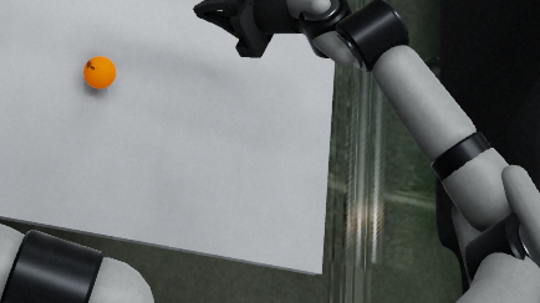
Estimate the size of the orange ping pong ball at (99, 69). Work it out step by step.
Actual size ≈ 4.0 cm
Edge pixels: (99, 56), (99, 89)
Size in pixels = 89 − 56 = 33 px
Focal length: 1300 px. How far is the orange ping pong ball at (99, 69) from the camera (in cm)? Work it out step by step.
Depth = focal length × actual size ÷ size in pixels = 1300 × 4.0 ÷ 33 = 157.6 cm
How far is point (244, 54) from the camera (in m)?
1.532
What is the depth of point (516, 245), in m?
1.278
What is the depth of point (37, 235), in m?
0.990
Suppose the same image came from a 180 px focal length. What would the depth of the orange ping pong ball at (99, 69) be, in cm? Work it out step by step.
Depth = focal length × actual size ÷ size in pixels = 180 × 4.0 ÷ 33 = 21.8 cm
